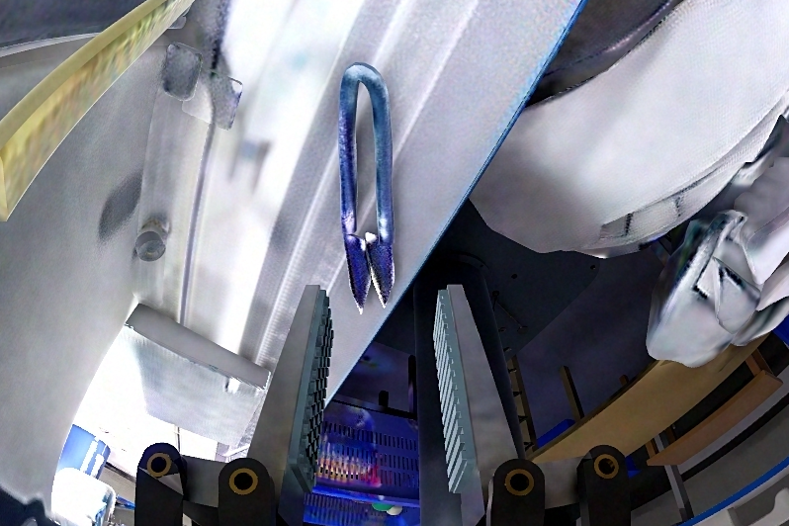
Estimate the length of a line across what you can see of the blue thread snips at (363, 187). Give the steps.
True span ≈ 2.2 cm
Endpoints: (340, 188), (392, 187)
Span in pixels = √((392 - 340)² + (188 - 187)²) = 52 px
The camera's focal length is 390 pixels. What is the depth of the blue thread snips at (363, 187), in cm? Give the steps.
Depth = focal length · true span / span in pixels = 390 · 2.2 / 52 = 16.5 cm
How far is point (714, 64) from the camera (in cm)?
21.1
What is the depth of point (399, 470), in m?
0.93
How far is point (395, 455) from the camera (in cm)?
96.5
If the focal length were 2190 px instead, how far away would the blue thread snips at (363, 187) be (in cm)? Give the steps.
Depth = focal length · true span / span in pixels = 2190 · 2.2 / 52 = 92.7 cm
